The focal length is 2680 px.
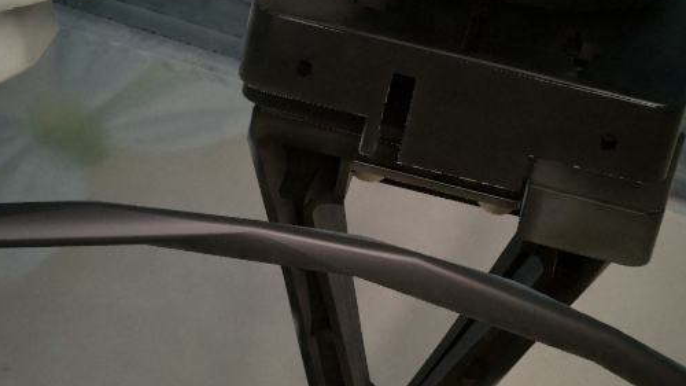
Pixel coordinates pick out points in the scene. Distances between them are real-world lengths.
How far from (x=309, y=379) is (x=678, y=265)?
177 mm

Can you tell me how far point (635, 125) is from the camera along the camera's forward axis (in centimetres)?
38.2

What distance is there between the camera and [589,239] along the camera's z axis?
0.39m

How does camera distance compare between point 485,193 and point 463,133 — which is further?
point 485,193

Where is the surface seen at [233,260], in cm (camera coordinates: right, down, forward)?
(-2.6, 1.6, 63.4)

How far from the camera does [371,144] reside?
0.39 m

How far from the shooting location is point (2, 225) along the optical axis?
0.633ft

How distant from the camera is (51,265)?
64.2 centimetres

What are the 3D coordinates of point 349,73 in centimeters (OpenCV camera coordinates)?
(0.1, -1.7, 38.5)

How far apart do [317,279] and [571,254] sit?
0.147ft

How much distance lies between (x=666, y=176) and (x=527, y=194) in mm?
20

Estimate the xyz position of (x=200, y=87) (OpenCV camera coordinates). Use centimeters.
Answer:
(-3.6, -2.7, 67.9)

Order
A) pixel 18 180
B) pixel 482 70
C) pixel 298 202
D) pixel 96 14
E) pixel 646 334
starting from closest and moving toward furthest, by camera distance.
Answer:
pixel 482 70
pixel 298 202
pixel 646 334
pixel 18 180
pixel 96 14

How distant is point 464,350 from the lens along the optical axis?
44.6 cm

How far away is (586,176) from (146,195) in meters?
0.28

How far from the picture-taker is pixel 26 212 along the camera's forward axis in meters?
0.19

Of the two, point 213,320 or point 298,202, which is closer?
point 298,202

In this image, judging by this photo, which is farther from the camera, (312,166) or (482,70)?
(312,166)

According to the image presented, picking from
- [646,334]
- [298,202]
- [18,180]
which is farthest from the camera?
[18,180]

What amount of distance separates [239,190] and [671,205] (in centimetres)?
10.4

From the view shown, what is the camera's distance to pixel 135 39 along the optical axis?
0.72m

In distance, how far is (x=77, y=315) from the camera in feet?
2.06
